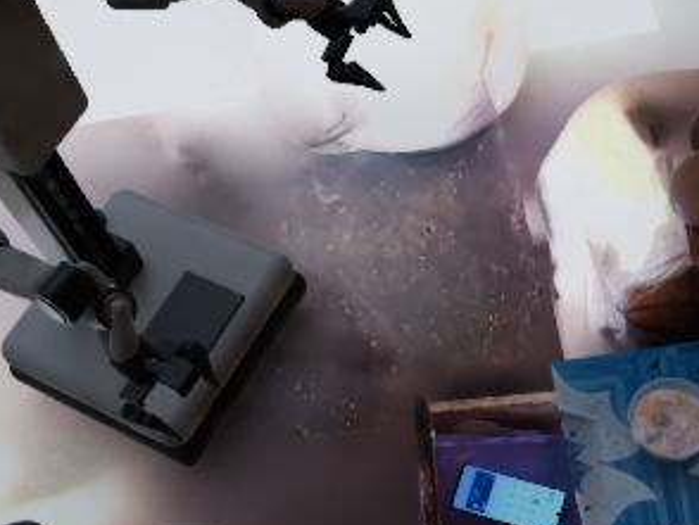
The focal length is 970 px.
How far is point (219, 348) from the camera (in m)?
1.956
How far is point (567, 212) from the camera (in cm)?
162.7
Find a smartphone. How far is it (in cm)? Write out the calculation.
Pixel: (488, 490)
Edges: (457, 486), (561, 515)
Apparent size = √((561 - 457)² + (515 - 486)²) = 108 px
True size ≈ 15.5 cm
Depth = focal length × true size / apparent size = 970 × 15.5 / 108 = 139.2 cm
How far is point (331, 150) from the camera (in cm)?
233.0
